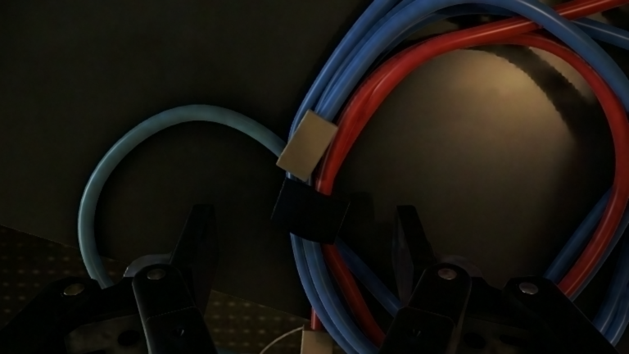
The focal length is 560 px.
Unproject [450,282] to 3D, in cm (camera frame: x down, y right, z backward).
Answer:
(2.6, 3.3, -13.6)

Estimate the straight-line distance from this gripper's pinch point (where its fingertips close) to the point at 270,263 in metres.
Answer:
0.032

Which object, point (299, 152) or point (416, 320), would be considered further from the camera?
point (299, 152)

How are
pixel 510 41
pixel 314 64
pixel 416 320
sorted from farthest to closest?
pixel 314 64 → pixel 510 41 → pixel 416 320

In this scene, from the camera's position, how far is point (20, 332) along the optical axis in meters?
0.120

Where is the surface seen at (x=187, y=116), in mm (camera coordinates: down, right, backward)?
(-21, -45, -196)

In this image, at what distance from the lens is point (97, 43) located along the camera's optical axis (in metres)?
0.198

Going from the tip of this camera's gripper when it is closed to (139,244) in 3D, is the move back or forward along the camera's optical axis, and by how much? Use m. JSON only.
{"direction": "forward", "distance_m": 0.022}

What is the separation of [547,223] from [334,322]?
0.089 m

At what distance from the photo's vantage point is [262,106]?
201 millimetres

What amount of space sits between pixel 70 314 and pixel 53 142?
98 millimetres

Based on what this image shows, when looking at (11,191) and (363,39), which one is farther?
(11,191)

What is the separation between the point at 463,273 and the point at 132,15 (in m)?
0.142

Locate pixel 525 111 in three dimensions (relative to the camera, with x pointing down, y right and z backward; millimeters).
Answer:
(-24, 76, -201)

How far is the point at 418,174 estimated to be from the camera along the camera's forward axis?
20.6 cm

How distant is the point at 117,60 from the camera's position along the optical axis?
0.199 m

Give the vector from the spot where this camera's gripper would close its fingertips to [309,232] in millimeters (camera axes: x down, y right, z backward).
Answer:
(3, 2, 3)

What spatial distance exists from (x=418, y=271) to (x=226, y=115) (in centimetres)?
8.9

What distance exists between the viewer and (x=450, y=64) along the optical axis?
19.9 cm

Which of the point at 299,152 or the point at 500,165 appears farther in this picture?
the point at 500,165

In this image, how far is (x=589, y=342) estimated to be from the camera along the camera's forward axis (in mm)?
116

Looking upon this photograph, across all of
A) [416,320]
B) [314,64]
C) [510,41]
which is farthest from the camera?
[314,64]

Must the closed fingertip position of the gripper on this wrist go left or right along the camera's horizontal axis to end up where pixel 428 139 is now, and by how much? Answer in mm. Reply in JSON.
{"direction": "right", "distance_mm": 45}

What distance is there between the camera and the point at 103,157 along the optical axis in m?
0.200

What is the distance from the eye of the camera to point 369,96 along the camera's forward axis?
0.590ft

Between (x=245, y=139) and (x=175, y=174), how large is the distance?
29 millimetres

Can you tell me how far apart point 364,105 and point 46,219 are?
4.99 inches
